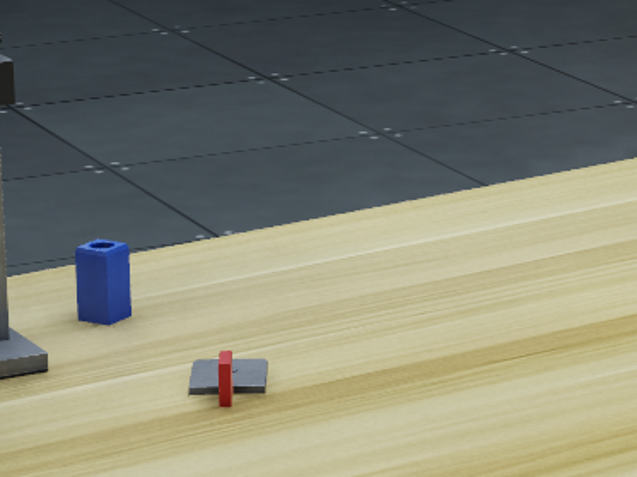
Prompt: From where this photo was taken, how far away is the small plate at (207, 378)?
Response: 1.90 metres

Prompt: Estimate the camera's range to the spot at pixel (291, 383).
Response: 1.91 metres

Prompt: How far is the spot at pixel (210, 450) from me, looking through this camera?
Response: 1.80 metres

Prompt: Need depth of the blue block at (99, 288) from the camera.
Response: 2.02 metres

Prompt: Distance of the spot at pixel (309, 428) from the lens?
Response: 1.83 metres

Prompt: What distance separates the blue block at (99, 288) from the small plate at (207, 378)?
Response: 0.15 metres

